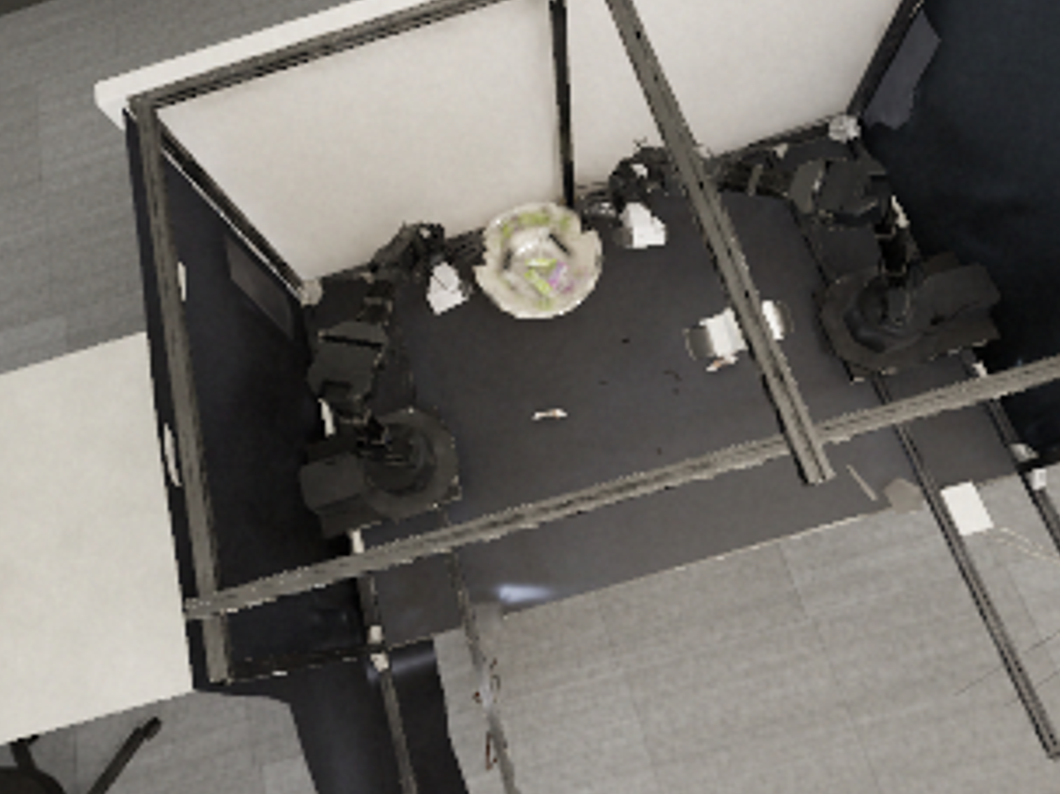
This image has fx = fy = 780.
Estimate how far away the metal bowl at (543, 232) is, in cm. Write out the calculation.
True span: about 23.4 cm
Edges: (538, 203), (538, 317)
Span in the image = 317 - 203 = 114 px
Distance from the camera = focal length * true span / span in the image = 780 * 23.4 / 114 = 160.1 cm
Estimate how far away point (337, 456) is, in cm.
146.5
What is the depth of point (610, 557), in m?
1.417
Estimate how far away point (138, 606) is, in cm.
152.1
